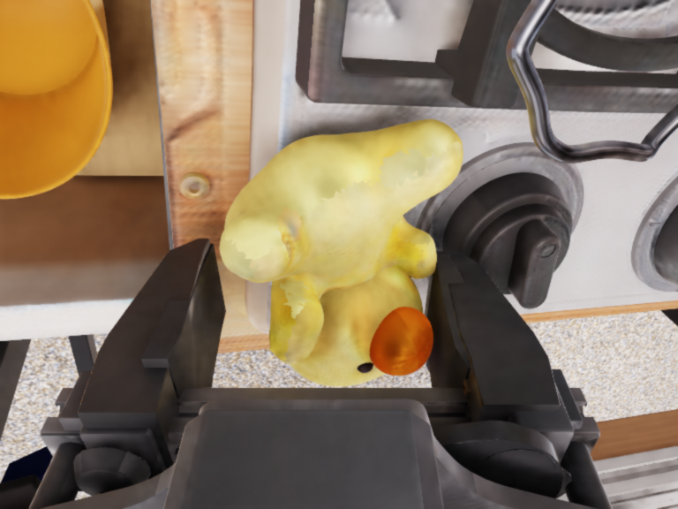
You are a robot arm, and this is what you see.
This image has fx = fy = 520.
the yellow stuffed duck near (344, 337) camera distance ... 113 mm
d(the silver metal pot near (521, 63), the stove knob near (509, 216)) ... 65 mm
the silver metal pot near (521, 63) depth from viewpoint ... 68 mm
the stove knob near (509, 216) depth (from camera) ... 128 mm
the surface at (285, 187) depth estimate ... 96 mm
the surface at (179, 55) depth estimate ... 111 mm
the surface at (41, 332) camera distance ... 159 mm
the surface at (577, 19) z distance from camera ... 115 mm
